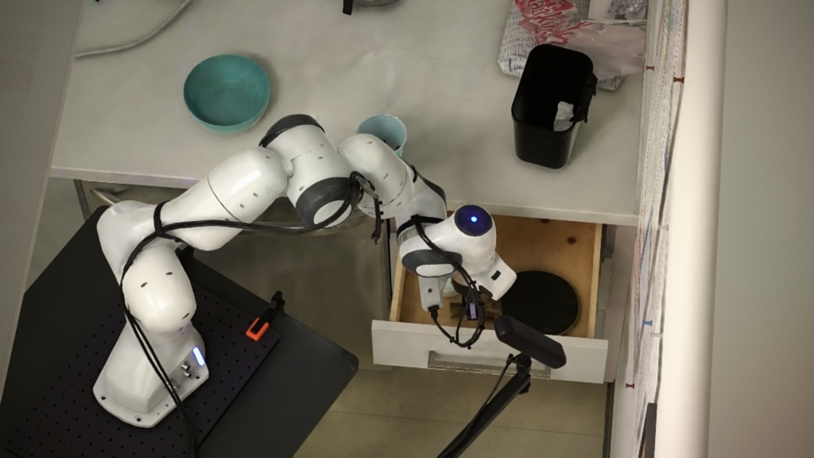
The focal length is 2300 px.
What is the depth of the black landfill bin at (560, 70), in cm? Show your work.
Actual size ~ 23.1 cm
Edges: (533, 163), (570, 49)
Size in the image = sqrt((570 - 533)**2 + (163 - 49)**2) = 120 px
Depth = focal length * actual size / size in the image = 2300 * 23.1 / 120 = 442.8 cm
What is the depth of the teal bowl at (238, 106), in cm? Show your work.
Actual size ~ 16.8 cm
Edges: (183, 94), (269, 94)
Size in the image = 269 - 183 = 86 px
Depth = focal length * actual size / size in the image = 2300 * 16.8 / 86 = 449.3 cm
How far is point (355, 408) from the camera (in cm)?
518.3
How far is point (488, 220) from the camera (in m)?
4.191
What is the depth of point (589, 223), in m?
4.604
